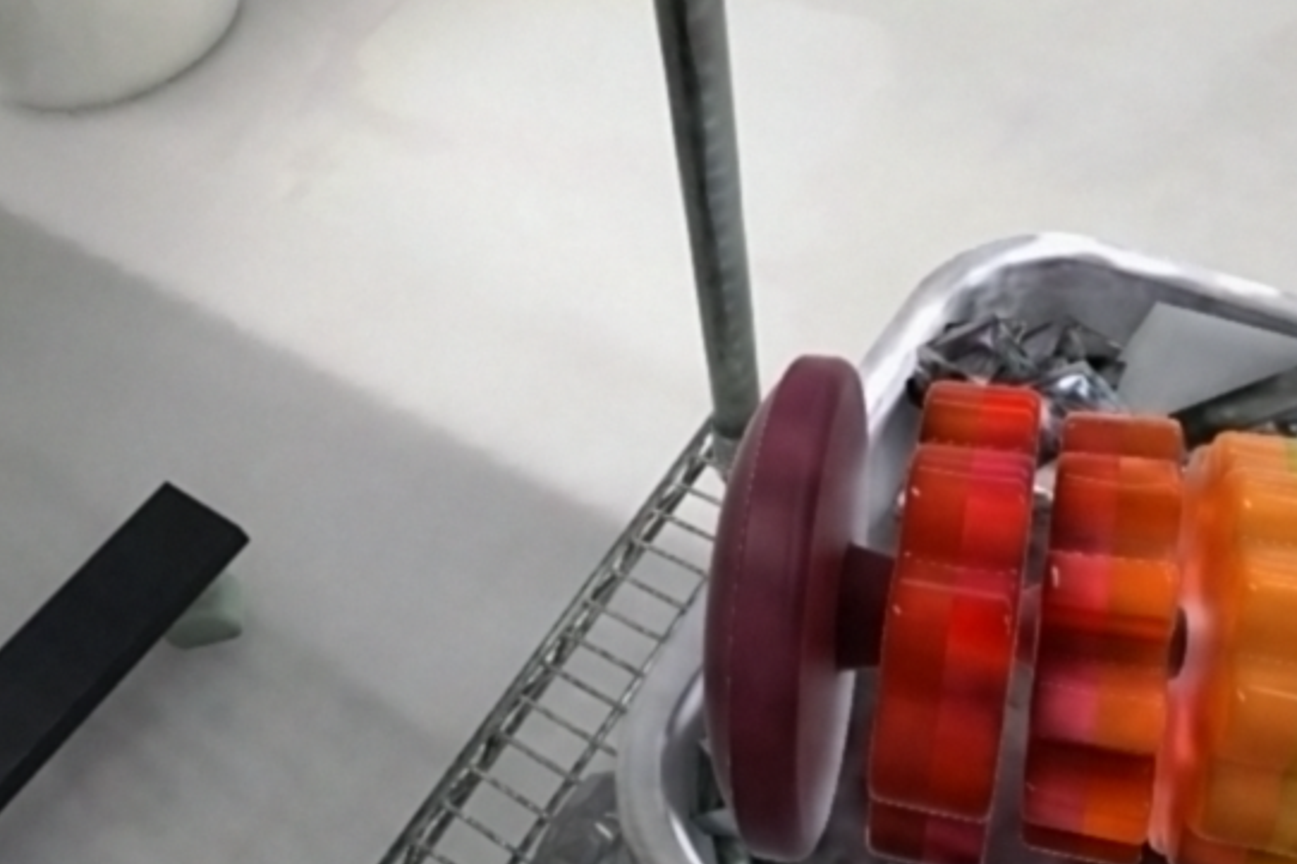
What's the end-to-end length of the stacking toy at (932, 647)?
Around 13.0 cm
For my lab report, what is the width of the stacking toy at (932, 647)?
Around 3.0 cm
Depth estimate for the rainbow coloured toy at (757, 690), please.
Around 28.8 cm
